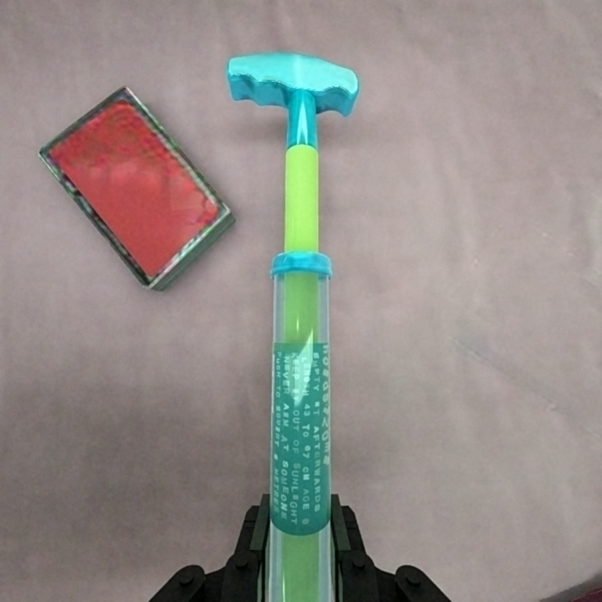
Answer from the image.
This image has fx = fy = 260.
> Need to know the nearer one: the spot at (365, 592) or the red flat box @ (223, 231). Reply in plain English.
The nearer one is the spot at (365, 592).
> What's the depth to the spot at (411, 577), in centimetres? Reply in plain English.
9.2 centimetres from the camera.
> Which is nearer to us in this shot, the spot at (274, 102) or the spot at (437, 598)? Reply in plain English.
The spot at (437, 598) is closer to the camera.
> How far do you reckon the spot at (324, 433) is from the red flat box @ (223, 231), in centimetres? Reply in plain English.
About 15.0 centimetres, straight-line.
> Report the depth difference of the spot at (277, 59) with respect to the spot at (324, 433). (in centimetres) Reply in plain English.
Roughly 2.3 centimetres farther from the camera.
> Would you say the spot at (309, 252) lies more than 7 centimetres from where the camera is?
Yes
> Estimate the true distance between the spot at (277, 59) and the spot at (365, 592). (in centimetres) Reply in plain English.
I'd say 23.9 centimetres.
